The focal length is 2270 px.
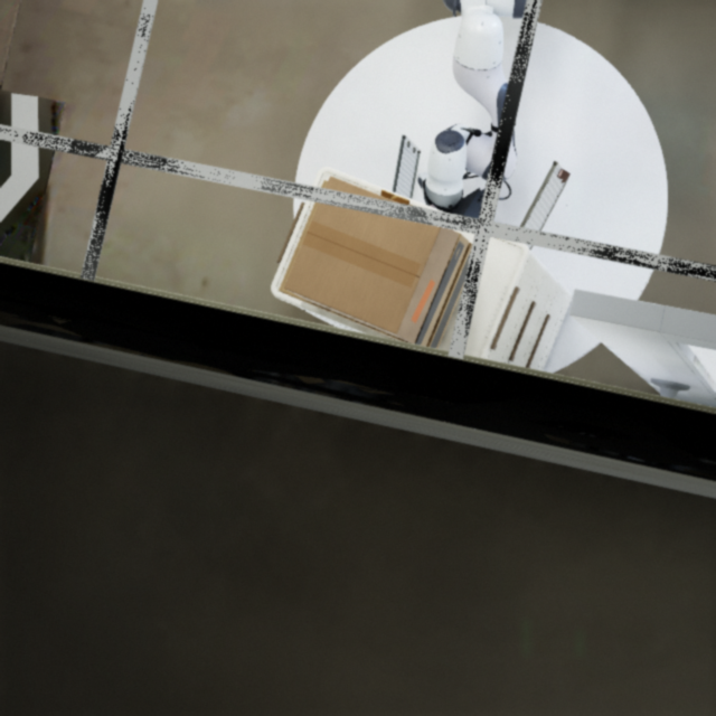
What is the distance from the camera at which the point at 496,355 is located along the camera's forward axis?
15.503ft

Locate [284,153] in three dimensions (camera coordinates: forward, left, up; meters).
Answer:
(6.349, 0.205, 0.572)

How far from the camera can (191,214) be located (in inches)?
251.60

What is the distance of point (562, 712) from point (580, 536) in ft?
1.546

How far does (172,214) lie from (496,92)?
1541 mm

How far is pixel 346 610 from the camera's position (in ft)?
20.361

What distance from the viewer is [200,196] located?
20.963ft

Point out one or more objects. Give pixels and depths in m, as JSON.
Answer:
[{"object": "cardboard box", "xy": [422, 338], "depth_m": 4.475}]

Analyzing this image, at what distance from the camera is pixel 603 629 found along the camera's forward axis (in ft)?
19.873

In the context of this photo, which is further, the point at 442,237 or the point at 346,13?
the point at 346,13

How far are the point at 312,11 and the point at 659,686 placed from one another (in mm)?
2095

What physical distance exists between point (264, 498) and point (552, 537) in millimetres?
807

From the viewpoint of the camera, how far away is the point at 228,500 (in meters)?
6.300

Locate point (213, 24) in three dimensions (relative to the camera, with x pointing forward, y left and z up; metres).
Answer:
(6.424, 0.411, 0.947)

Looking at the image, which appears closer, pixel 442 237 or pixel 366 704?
pixel 442 237

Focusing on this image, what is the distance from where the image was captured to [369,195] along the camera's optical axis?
4.287 meters

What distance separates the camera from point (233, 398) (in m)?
6.321

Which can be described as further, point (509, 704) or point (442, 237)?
point (509, 704)
